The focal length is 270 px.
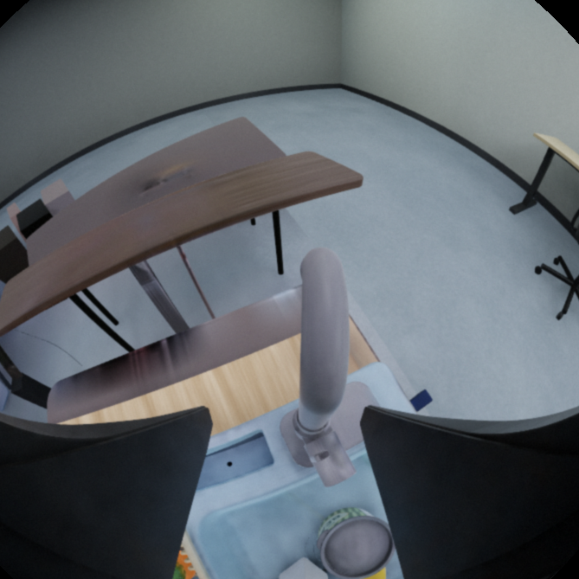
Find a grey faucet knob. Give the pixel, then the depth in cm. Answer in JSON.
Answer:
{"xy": [336, 464], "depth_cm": 15.2}

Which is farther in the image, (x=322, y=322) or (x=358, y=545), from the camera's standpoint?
(x=358, y=545)

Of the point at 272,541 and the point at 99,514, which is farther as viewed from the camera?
the point at 272,541

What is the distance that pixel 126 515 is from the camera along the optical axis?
0.03 metres

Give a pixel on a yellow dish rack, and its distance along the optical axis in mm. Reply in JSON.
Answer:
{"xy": [195, 559], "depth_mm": 132}

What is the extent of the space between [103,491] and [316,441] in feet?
0.52

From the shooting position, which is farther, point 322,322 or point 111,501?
point 322,322

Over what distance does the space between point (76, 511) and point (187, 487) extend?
0.168 feet

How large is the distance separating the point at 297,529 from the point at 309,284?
10.24 inches

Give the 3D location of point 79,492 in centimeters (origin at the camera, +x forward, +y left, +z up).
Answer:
(2.3, 3.2, -3.1)

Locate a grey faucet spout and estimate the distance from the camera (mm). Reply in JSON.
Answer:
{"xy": [321, 331], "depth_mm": 96}

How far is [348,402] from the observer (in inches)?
8.59

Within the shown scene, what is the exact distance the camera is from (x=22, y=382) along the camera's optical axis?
0.54 m

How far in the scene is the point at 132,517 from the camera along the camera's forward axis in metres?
0.03

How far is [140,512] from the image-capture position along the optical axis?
0.04m

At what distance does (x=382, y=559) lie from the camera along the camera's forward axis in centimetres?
13.7

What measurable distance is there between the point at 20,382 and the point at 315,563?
3.300ft

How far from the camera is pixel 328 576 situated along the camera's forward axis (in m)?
0.16

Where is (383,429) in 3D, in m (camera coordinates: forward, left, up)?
(0.074, -0.031, -0.045)

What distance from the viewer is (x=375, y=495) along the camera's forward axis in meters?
0.21
